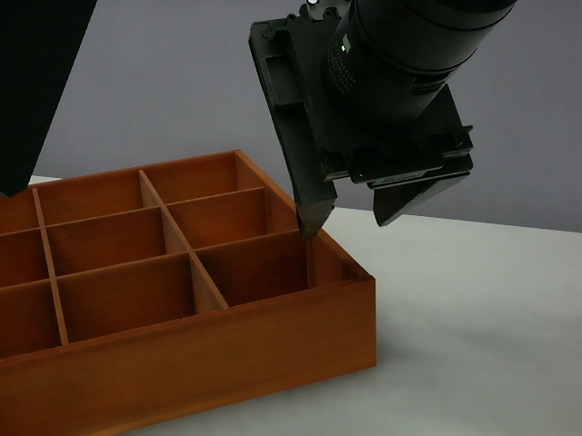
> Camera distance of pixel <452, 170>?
Close to 41.7 centimetres.
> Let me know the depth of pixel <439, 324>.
Its depth is about 51.5 centimetres.
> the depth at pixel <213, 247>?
50.6 centimetres from the camera.
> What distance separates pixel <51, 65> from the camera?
4.4 centimetres.
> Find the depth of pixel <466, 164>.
Pixel <466, 164> sits about 42.0 centimetres away.
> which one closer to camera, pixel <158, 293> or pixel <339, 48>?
Pixel <339, 48> sits closer.
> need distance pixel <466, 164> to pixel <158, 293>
Roughly 20.7 centimetres in a straight line.
